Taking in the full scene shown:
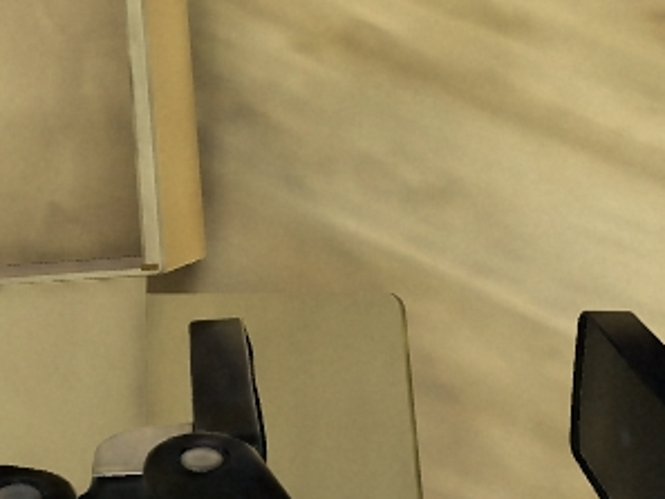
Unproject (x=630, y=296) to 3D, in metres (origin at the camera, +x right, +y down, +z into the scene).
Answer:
(0.076, 0.012, 0.328)

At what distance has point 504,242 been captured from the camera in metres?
0.328

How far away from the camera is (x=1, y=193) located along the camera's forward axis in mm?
327

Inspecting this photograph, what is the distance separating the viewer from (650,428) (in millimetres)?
147

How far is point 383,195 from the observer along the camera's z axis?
12.93 inches

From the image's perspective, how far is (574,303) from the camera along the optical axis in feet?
1.078

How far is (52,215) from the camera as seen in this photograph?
0.327 metres

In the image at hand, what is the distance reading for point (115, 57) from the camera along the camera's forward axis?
325mm

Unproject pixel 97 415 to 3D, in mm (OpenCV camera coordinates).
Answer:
(-49, 34, 251)

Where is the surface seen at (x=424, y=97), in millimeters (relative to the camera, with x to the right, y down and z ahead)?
(24, -40, 327)

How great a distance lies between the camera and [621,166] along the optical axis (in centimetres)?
32.7

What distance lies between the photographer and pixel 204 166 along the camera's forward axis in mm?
329
